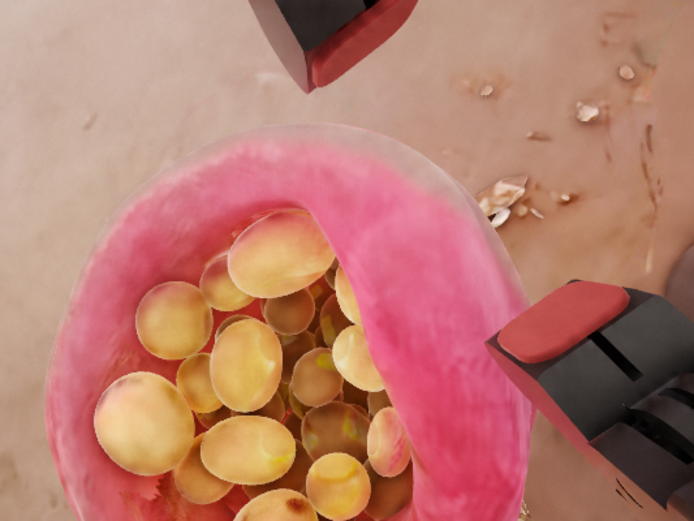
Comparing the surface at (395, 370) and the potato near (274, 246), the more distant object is the potato near (274, 246).
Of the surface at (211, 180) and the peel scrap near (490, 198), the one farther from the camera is the peel scrap near (490, 198).
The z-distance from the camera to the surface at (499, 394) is 0.165 m.
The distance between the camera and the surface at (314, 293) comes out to 0.390 m.
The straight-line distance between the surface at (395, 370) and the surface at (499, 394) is 0.048 m.
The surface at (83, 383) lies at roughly 0.259 m from the camera.
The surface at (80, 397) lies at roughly 0.255 m from the camera.
